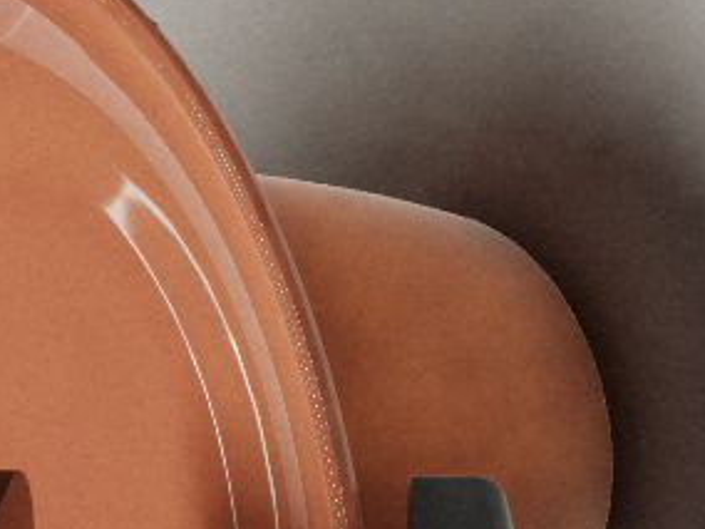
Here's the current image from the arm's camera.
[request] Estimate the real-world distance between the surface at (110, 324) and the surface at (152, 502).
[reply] Approximately 15 millimetres.
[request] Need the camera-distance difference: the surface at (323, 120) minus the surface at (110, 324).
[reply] Approximately 47 millimetres.
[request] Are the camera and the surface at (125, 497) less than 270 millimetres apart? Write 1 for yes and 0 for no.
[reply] 1
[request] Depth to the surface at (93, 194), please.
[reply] Approximately 161 millimetres.
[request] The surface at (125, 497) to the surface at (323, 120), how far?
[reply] Approximately 59 millimetres.
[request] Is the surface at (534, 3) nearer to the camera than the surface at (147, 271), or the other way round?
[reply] The surface at (147, 271).
